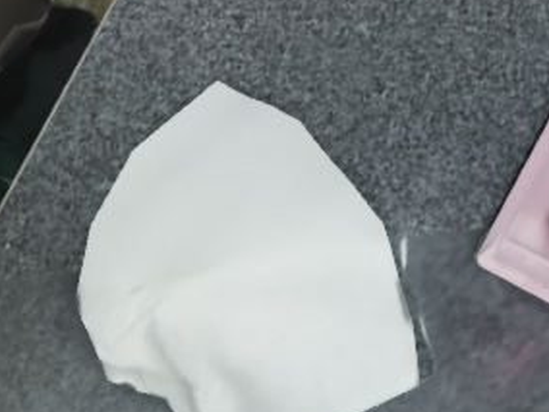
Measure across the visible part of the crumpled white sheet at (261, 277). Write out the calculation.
Real span ≈ 14.1 cm
Edges: (129, 387), (361, 196)
Span in the image = √((361 - 129)² + (387 - 196)²) = 301 px
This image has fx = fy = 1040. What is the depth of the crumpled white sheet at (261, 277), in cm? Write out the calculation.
Depth = focal length · real span / span in the image = 1040 · 14.1 / 301 = 48.7 cm
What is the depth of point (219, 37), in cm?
51.7
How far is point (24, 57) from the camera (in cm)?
128.1
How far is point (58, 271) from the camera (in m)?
0.494
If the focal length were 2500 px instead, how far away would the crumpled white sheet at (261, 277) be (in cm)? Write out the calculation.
Depth = focal length · real span / span in the image = 2500 · 14.1 / 301 = 117.1 cm
